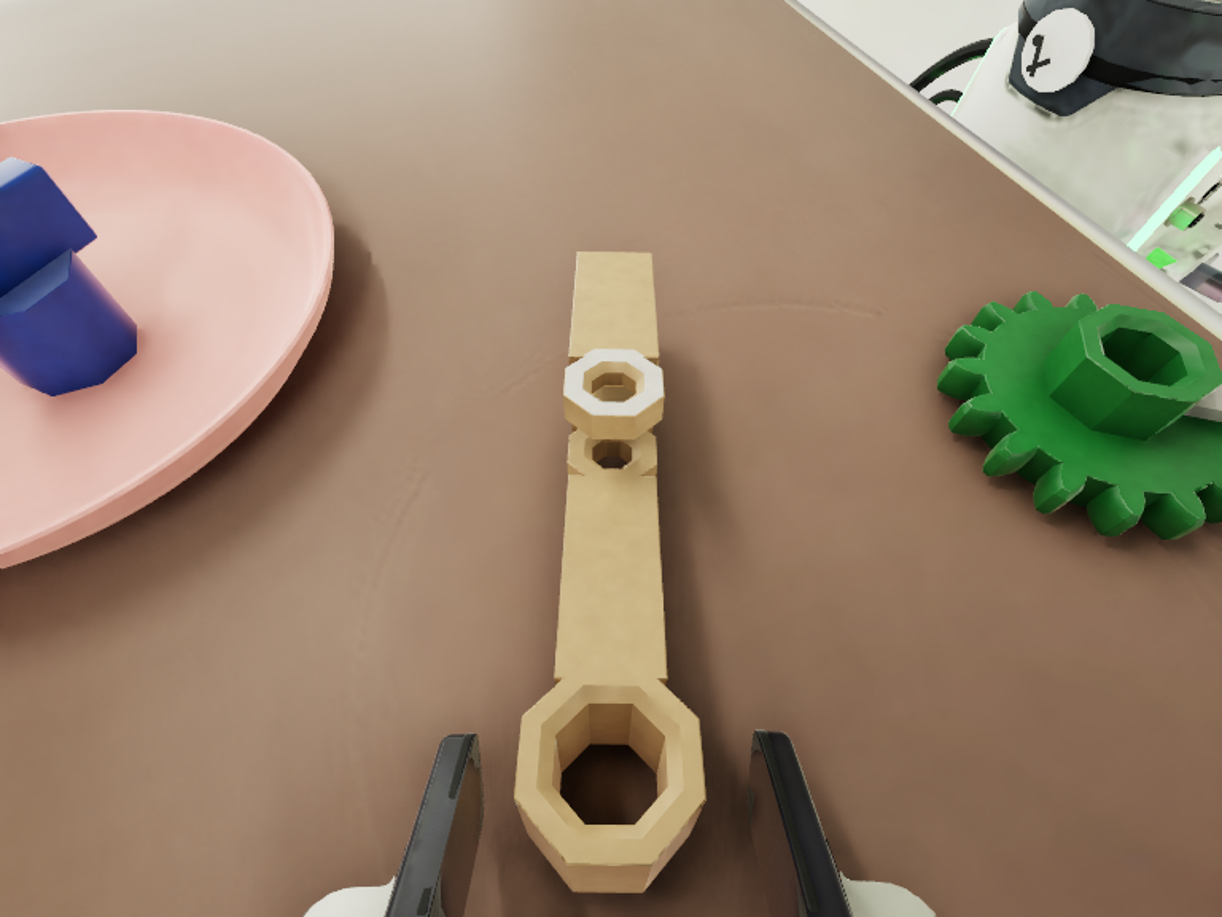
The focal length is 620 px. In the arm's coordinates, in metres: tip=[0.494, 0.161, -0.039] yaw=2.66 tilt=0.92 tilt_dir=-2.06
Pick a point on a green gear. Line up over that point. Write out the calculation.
Green gear: pixel (1128, 419)
Where the gripper would land: (613, 768)
Gap right in the picture ≈ 0.139 m
Gap up in the picture ≈ 0.083 m
Picture right, in the arm's axes = (cos(yaw), sin(yaw)) = (cos(2.66), sin(2.66)) = (-0.886, 0.463)
Picture up, in the arm's axes = (-sin(yaw), cos(yaw)) = (-0.463, -0.886)
Move = gap right × picture right + gap up × picture up = 0.139 × (-0.886, 0.463) + 0.083 × (-0.463, -0.886) = (-0.162, -0.009) m
Goal = tip + move = (0.494, 0.161) + (-0.162, -0.009) = (0.332, 0.152) m
Distance to move = √((-0.162)² + (-0.009)²) = 0.162 m
Lined up already (within 0.02 m)? 0.162 ≥ 0.02, so no
